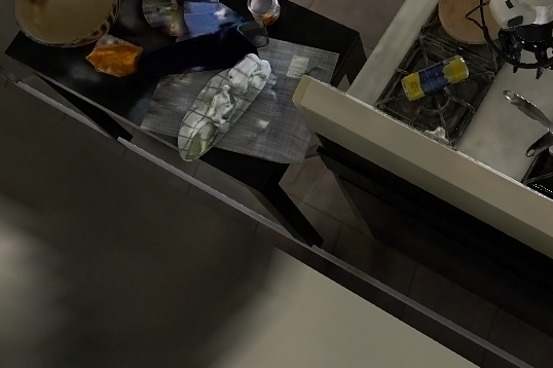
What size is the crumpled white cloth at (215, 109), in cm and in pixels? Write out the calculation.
Physical span ≈ 32.0 cm
Opposite edges: (180, 152), (259, 57)
Apparent span = √((259 − 180)² + (152 − 57)²) = 124 px
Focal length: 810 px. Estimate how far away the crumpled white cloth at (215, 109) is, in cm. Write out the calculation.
Depth = focal length × physical span / apparent span = 810 × 32.0 / 124 = 209.0 cm
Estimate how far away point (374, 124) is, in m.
1.622
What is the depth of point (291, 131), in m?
2.107
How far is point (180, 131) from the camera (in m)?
2.129
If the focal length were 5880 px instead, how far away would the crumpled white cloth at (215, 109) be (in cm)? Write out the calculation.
Depth = focal length × physical span / apparent span = 5880 × 32.0 / 124 = 1517.4 cm
